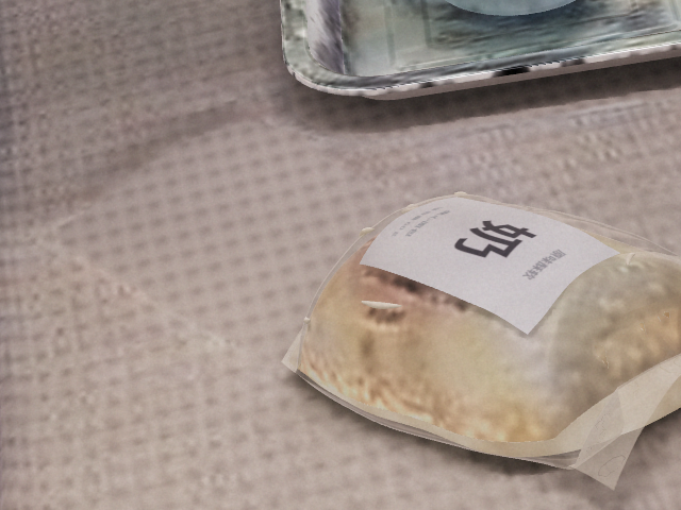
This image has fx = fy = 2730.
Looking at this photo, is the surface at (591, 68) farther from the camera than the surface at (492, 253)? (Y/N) Y.
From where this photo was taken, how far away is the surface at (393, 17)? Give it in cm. 105.3
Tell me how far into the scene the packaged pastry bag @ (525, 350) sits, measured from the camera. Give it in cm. 81.8
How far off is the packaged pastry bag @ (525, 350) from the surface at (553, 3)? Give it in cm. 22.0
